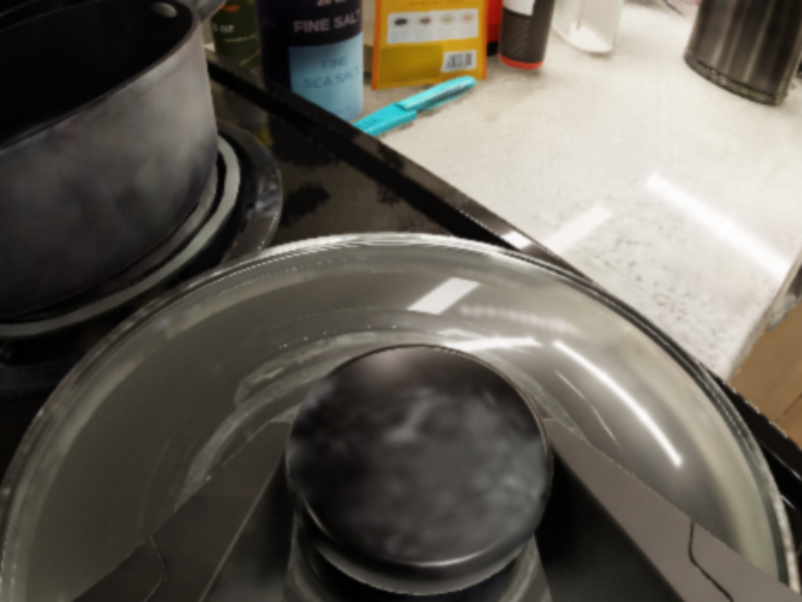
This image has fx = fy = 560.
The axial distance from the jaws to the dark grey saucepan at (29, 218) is 10.6 centimeters.
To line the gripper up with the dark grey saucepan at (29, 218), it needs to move 13.3 centimeters left.
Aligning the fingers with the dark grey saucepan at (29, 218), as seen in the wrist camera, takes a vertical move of 1.6 centimeters up.
